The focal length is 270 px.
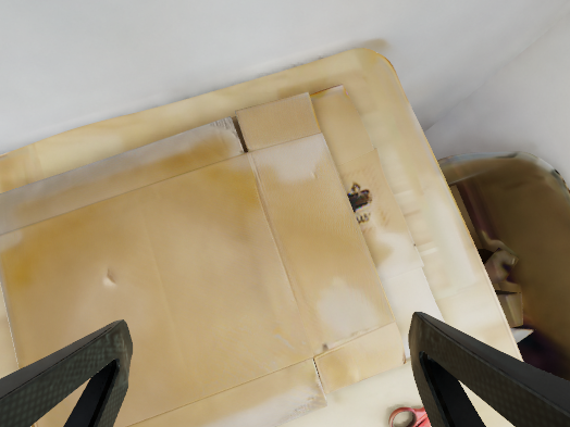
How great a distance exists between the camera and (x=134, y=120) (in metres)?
0.425

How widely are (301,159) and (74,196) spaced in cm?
31.4

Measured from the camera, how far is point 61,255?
1.126ft

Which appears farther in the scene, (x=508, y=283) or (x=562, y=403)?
(x=508, y=283)

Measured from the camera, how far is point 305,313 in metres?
0.348

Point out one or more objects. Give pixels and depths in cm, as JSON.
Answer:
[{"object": "red handled scissors", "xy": [419, 416], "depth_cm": 37.0}, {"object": "brown cardboard box", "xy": [219, 285], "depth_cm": 34.6}]

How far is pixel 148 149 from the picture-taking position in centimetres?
37.6

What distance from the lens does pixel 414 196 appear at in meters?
0.429

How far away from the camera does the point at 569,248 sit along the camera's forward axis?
73.4 centimetres

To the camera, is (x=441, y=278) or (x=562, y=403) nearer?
(x=562, y=403)

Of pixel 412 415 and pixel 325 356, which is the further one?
pixel 412 415

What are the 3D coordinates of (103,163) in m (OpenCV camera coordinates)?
(-0.254, -0.070, 0.371)

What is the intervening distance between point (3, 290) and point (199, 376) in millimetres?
276

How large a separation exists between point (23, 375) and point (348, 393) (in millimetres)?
411

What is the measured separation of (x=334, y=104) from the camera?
1.379ft

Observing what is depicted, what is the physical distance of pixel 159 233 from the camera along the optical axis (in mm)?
352

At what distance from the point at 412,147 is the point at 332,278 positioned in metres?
0.248

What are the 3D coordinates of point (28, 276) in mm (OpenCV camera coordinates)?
(-333, 81, 338)
